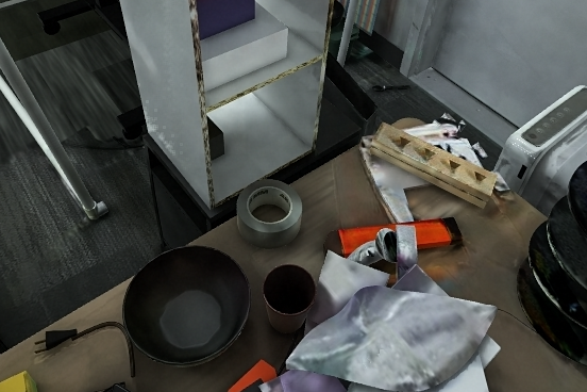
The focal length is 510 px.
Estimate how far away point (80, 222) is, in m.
1.673
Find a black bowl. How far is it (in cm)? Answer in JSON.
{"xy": [212, 311], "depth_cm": 74.7}
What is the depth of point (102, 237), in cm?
163.8
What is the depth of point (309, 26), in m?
1.060
